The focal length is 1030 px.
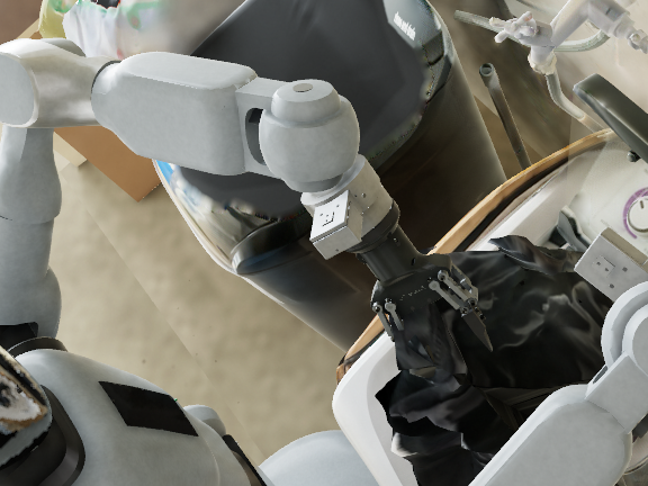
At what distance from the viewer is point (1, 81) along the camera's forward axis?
1.091 metres

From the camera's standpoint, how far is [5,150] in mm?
1197

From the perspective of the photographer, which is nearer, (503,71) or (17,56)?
(17,56)

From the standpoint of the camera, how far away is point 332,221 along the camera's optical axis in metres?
0.930

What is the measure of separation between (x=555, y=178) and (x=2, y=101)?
766mm

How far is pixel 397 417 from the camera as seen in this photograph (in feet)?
3.662

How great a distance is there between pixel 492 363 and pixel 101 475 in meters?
0.437

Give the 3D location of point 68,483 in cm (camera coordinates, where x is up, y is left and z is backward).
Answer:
(-25.7, 27.4, -110.7)

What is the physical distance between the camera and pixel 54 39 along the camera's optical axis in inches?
45.31

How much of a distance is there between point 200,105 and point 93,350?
6.304ft

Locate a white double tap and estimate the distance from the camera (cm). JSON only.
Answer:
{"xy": [612, 11], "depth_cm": 113.5}

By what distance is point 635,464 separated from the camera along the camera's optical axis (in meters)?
1.470

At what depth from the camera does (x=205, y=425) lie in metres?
1.442

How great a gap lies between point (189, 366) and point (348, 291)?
85.4 cm

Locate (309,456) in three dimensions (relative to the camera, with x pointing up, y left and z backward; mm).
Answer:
(-453, 30, -2193)

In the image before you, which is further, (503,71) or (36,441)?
(503,71)

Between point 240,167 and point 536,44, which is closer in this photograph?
point 240,167

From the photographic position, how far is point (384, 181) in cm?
169.9

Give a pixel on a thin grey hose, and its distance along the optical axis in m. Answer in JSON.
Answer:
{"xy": [551, 83], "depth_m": 1.282}
